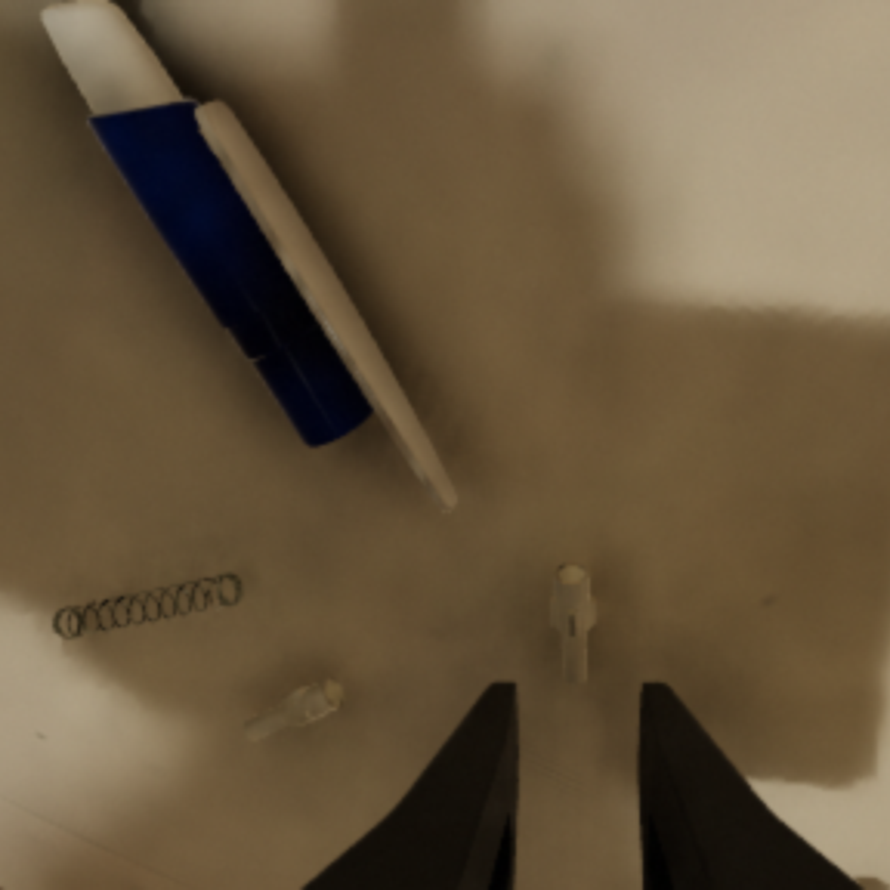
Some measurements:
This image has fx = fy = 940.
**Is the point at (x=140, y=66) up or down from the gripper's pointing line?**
up

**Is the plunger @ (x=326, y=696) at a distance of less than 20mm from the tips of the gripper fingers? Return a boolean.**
false

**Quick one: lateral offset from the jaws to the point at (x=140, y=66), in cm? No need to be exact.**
left 4cm

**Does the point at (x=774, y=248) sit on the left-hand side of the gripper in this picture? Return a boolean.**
false

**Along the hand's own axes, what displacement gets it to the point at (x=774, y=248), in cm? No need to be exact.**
right 2cm, up 6cm, forward 1cm

